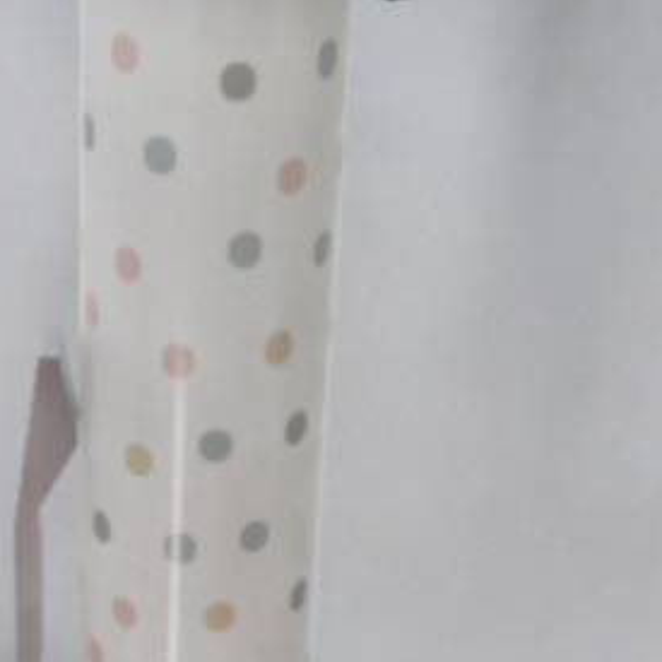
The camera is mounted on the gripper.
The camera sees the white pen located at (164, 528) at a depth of 6.5 centimeters.
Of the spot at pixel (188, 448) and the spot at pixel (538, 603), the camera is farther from the spot at pixel (538, 603).
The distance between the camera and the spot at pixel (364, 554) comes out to 15.2 centimeters.
